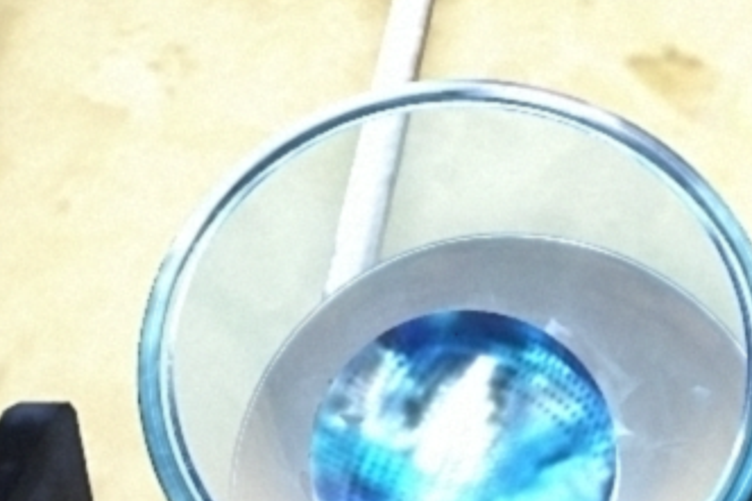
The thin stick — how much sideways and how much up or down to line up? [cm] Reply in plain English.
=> 1.1 cm to the left and 1.3 cm up in the end effector's frame.
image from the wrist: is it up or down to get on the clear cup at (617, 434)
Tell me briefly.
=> Down, in the image.
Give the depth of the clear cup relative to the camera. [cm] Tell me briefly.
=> Depth: 17.8 cm.
